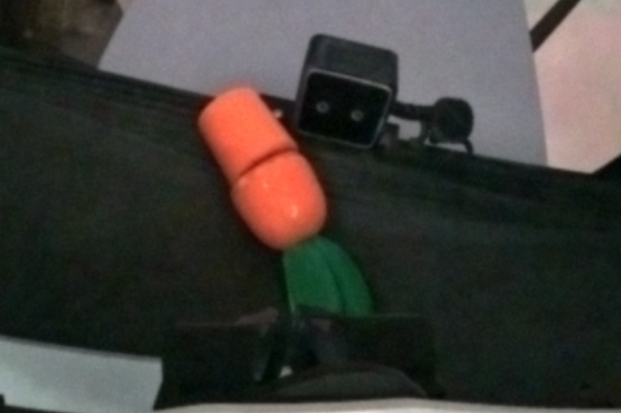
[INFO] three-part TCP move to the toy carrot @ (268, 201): Left: 7 mm, up: 39 mm, forward: 48 mm.
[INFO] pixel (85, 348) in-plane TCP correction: Left: 89 mm, down: 29 mm.
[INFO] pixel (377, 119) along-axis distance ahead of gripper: 83 mm.
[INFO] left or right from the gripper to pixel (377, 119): Right.
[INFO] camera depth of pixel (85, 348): 226 mm.
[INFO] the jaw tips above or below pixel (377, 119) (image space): Below.
